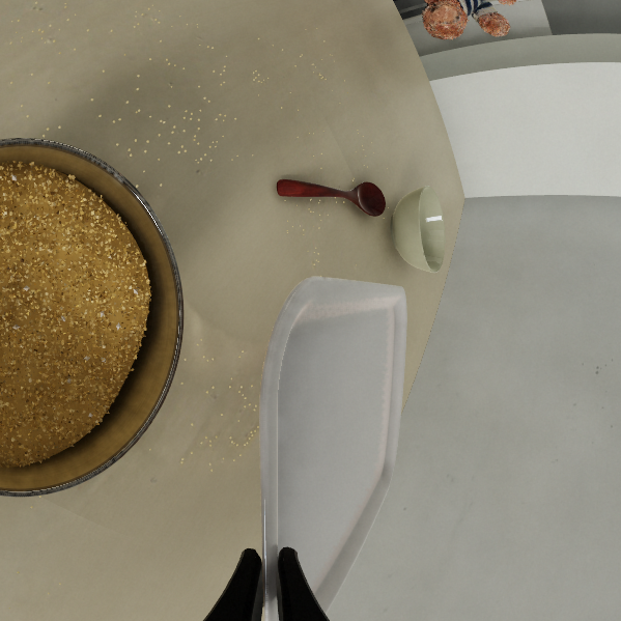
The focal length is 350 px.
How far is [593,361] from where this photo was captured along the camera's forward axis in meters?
0.44

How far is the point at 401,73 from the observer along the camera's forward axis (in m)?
0.54

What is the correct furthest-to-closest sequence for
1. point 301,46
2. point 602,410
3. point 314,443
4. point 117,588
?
point 602,410
point 301,46
point 117,588
point 314,443

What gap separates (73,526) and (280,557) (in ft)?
0.53

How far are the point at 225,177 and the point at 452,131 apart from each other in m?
0.75

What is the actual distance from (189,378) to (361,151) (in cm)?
33.9

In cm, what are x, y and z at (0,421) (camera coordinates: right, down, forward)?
(-12.5, 4.4, 9.7)

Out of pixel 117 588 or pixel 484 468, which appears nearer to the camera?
pixel 117 588

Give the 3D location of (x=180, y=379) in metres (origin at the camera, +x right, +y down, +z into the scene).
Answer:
(-0.088, 0.047, 0.224)

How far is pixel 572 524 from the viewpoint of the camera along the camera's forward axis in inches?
12.04

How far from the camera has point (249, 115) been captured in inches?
10.26

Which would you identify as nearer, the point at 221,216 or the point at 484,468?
the point at 221,216

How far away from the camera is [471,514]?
386mm

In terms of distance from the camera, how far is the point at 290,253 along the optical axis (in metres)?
0.31

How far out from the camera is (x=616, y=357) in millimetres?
419

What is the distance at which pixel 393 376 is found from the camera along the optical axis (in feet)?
1.04

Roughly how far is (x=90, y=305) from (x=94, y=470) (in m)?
0.07
